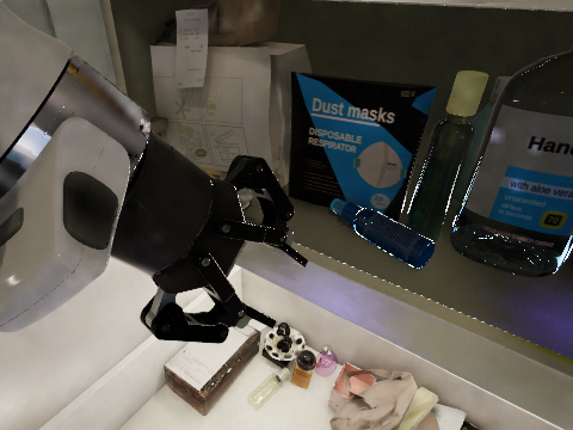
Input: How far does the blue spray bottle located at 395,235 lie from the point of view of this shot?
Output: 15.5 in.
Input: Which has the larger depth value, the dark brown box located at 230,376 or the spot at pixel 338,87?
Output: The dark brown box located at 230,376 is the farther one.
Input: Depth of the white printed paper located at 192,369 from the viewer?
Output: Looks like 31.5 in.
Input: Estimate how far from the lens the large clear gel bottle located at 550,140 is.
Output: I'd estimate 12.7 in.
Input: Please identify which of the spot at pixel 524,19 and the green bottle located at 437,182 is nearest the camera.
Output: The green bottle located at 437,182 is closest.
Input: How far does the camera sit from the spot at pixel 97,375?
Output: 26.6 in.
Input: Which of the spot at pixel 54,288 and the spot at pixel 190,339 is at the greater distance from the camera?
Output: It would be the spot at pixel 190,339.
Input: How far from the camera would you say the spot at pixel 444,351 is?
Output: It's roughly 14.0 in from the lens.
